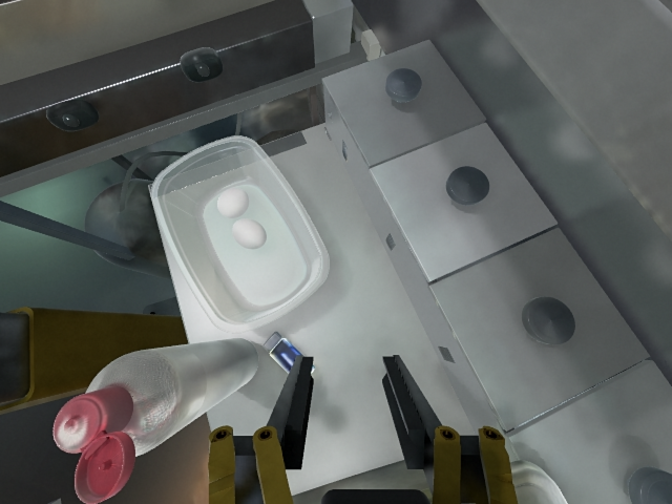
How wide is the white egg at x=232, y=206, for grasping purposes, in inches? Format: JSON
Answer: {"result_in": 1.7}
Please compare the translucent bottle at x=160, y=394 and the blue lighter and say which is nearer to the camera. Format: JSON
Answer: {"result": "translucent bottle"}
